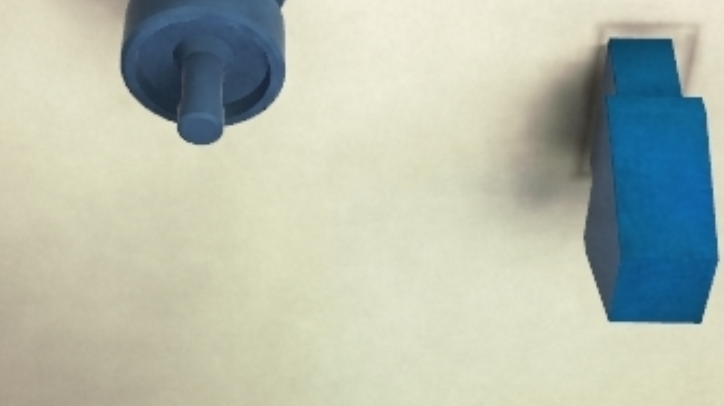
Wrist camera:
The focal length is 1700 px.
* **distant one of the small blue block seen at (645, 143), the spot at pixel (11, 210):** spot at pixel (11, 210)
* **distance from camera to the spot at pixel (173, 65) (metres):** 0.140
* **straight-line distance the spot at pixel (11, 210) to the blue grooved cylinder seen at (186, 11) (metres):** 0.062
